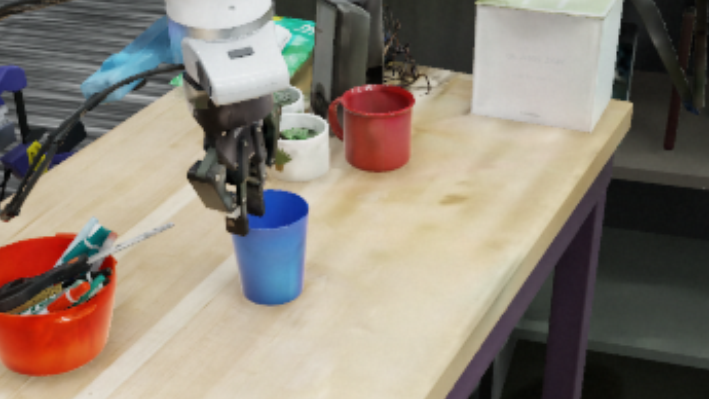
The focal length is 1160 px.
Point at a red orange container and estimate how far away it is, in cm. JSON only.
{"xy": [48, 340], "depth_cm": 103.0}
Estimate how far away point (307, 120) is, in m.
1.41
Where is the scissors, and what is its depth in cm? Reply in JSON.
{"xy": [27, 291], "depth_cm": 105.2}
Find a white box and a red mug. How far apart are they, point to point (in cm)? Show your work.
White box: pixel (564, 23), depth ≈ 140.9 cm
Red mug: pixel (377, 124), depth ≈ 135.3 cm
Gap across the image ≈ 26.5 cm
Depth gap = 140.9 - 135.3 = 5.6 cm
Straight-line distance = √(gap across the image² + depth gap²) = √(26.5² + 5.6²) = 27.1 cm
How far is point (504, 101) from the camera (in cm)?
149.6
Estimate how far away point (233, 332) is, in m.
1.12
